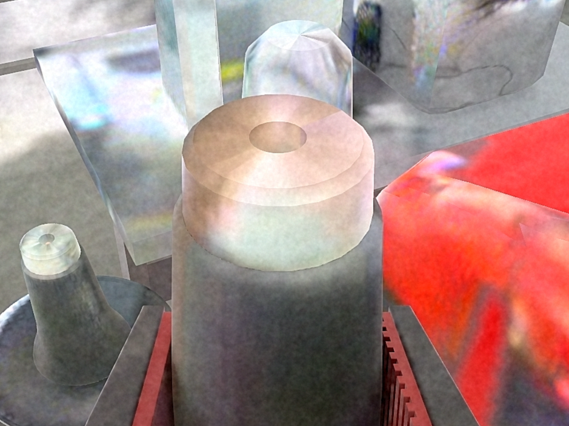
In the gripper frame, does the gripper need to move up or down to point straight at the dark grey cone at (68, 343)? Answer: down
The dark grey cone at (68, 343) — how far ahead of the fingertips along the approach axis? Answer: 240 millimetres
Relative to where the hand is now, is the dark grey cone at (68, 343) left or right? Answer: left
